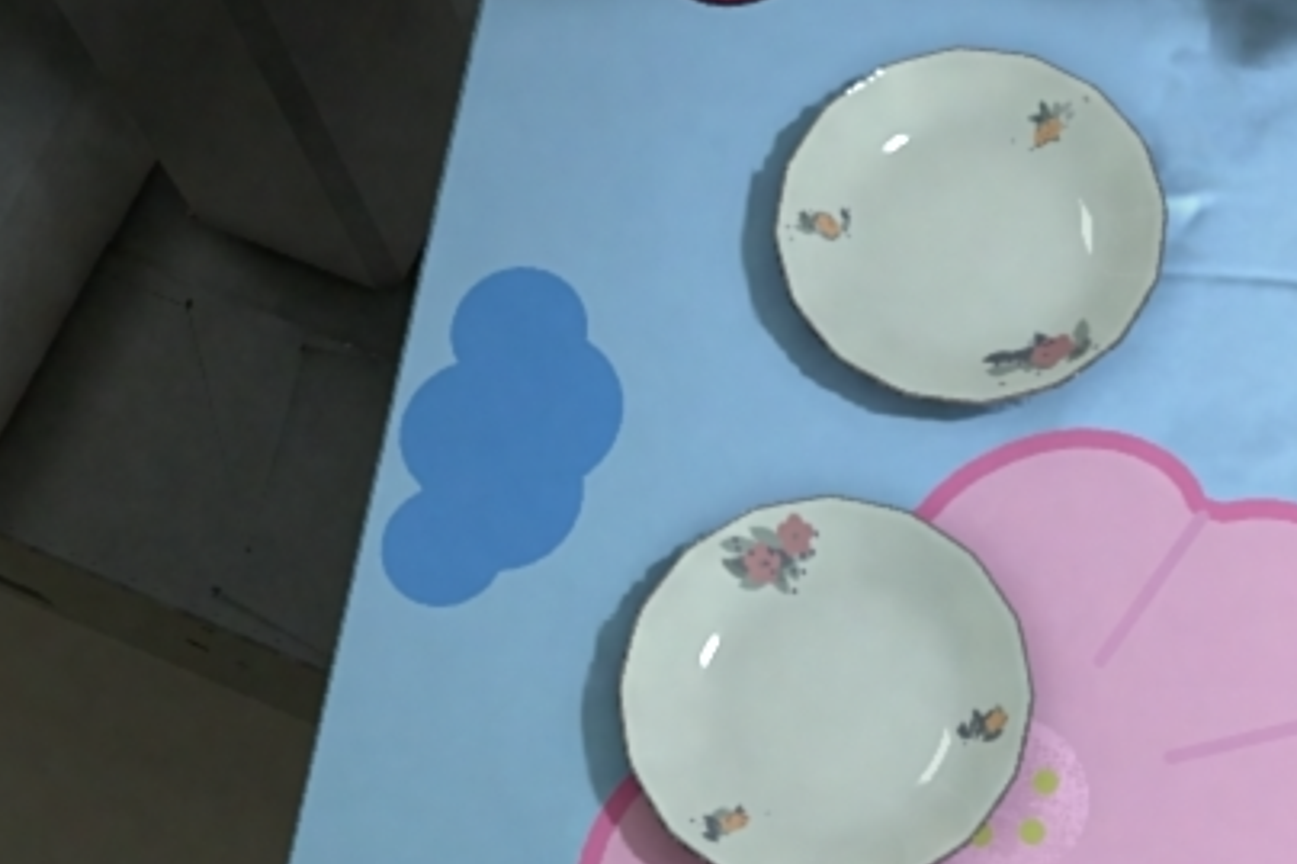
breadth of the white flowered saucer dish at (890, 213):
114 mm
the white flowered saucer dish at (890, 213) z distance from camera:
791 mm
